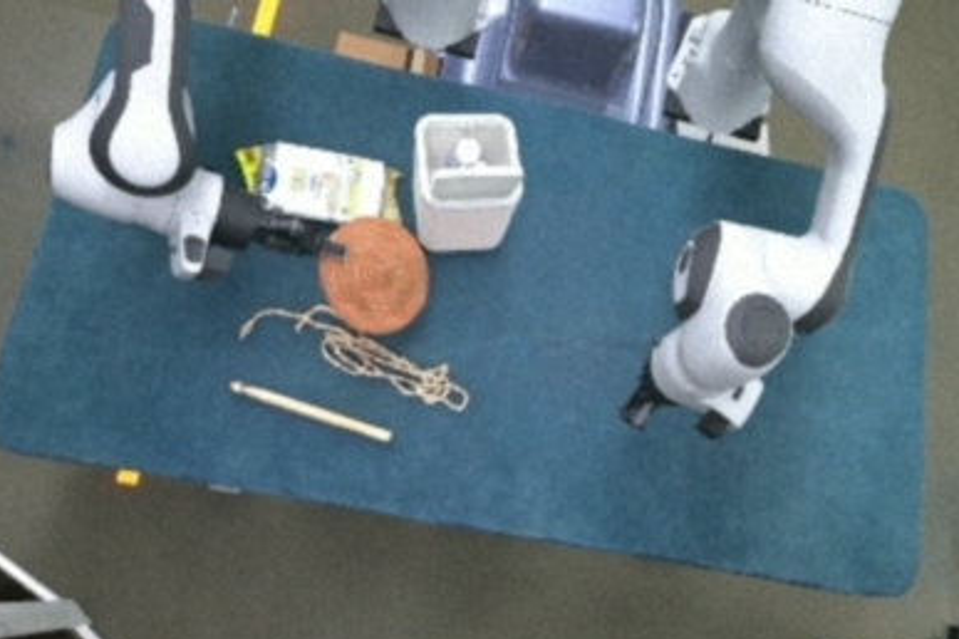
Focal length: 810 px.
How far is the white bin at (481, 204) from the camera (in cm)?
117.7
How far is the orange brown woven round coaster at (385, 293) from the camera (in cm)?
110.5
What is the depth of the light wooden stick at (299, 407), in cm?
113.6
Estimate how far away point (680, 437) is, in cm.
125.3
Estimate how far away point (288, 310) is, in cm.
119.8
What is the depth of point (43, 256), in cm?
115.9
